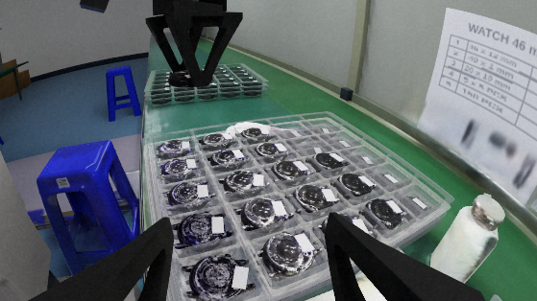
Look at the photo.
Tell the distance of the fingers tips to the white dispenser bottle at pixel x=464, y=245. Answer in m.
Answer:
0.22
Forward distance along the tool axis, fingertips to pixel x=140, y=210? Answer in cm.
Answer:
16
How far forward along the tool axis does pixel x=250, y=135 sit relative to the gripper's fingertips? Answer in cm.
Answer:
27
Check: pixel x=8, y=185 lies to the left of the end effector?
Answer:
Yes
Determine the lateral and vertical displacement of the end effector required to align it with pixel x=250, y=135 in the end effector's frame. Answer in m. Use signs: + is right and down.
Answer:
(0.01, 0.07)
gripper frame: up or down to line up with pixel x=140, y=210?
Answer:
down
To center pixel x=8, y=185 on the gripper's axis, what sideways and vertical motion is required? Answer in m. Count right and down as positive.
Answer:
(-0.39, 0.09)
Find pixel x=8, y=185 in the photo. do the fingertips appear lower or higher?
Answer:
Lower
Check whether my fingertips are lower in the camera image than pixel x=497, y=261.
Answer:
No
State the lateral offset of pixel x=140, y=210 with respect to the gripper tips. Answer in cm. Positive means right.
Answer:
-14
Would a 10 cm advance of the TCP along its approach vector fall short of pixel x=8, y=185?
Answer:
Yes
